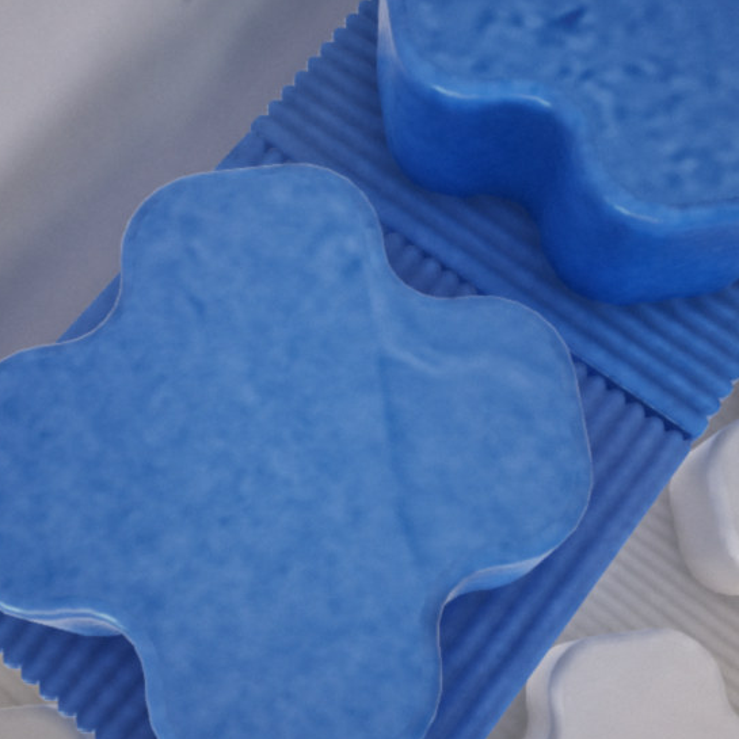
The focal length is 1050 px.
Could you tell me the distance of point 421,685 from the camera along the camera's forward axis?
8.04 inches

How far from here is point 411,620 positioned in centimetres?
20.8

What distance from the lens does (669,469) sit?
10.59 inches

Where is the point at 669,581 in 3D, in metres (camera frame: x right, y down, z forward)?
(0.117, 0.083, 0.409)

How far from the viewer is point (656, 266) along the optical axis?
0.26 meters

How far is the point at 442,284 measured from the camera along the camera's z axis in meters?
0.28

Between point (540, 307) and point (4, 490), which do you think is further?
point (540, 307)

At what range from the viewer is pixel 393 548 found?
212 mm

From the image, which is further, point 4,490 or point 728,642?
point 728,642

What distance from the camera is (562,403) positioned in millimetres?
222

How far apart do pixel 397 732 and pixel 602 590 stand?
0.22 meters

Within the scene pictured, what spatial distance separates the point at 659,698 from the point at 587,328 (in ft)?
0.47

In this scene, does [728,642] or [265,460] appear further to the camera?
[728,642]

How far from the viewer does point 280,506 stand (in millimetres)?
215

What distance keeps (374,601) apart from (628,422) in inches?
3.83

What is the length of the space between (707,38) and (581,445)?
0.10 m

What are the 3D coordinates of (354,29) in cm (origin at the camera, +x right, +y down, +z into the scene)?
(-0.4, -10.0, 31.0)

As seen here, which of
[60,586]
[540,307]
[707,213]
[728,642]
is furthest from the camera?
[728,642]

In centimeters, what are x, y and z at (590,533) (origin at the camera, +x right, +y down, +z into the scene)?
(5.6, 4.2, 26.5)

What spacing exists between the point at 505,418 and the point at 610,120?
0.08 m

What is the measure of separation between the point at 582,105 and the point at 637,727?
0.687 ft

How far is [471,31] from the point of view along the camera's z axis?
24.9 centimetres

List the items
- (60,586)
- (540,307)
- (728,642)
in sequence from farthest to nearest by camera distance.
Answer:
1. (728,642)
2. (540,307)
3. (60,586)
